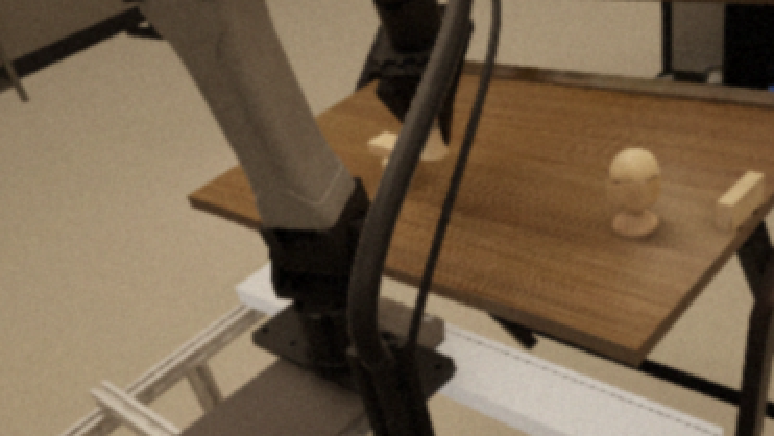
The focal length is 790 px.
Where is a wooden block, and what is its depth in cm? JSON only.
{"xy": [752, 195], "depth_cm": 71.0}
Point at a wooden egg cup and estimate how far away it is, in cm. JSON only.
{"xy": [635, 224], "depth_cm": 72.9}
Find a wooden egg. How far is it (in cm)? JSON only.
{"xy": [639, 163], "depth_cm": 69.0}
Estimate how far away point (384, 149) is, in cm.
89.5
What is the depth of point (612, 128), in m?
0.910
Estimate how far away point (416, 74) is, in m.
0.741
